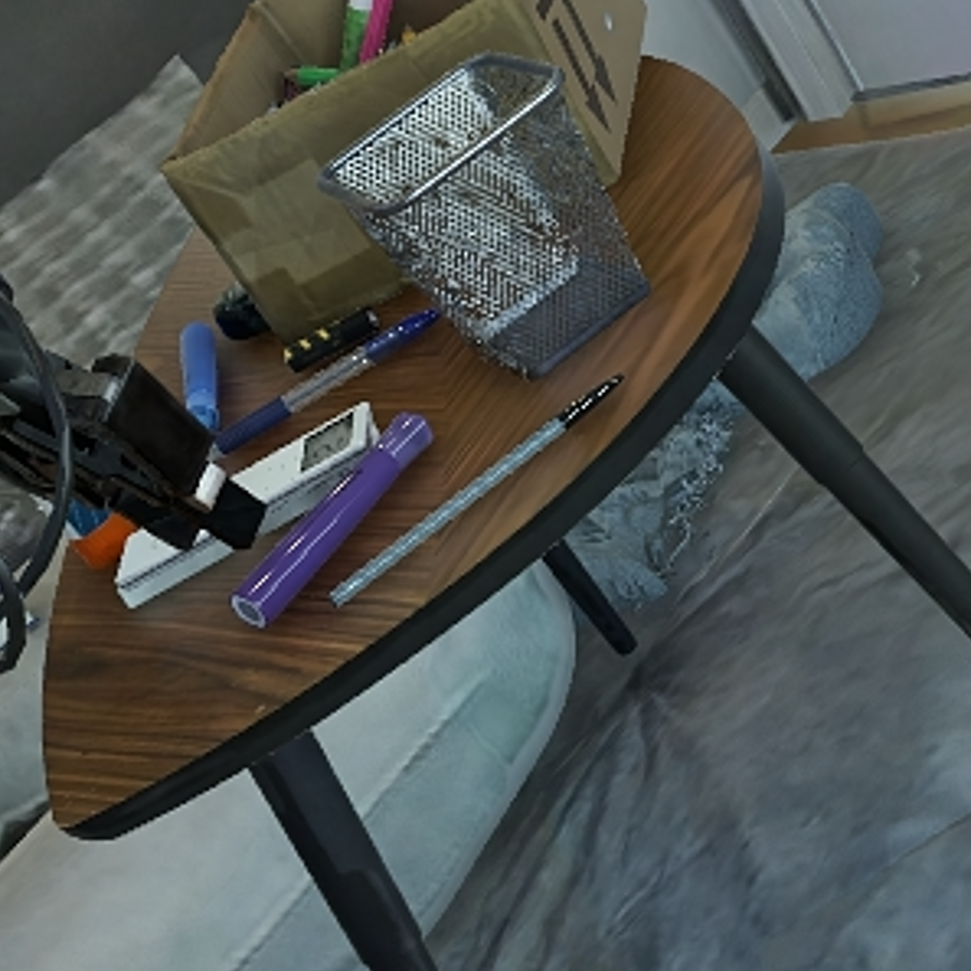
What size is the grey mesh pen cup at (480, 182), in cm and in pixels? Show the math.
Real size ≈ 13.3 cm
Edge pixels: (415, 97), (597, 334)
Apparent size = √((597 − 415)² + (334 − 97)²) = 299 px
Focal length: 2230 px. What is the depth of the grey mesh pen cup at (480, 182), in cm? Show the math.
Distance from the camera = focal length × real size / apparent size = 2230 × 13.3 / 299 = 99.2 cm
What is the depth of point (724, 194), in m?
1.009
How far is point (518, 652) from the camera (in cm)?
160.2
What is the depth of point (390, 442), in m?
0.948
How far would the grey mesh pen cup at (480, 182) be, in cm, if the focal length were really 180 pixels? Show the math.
Distance from the camera = focal length × real size / apparent size = 180 × 13.3 / 299 = 8.0 cm
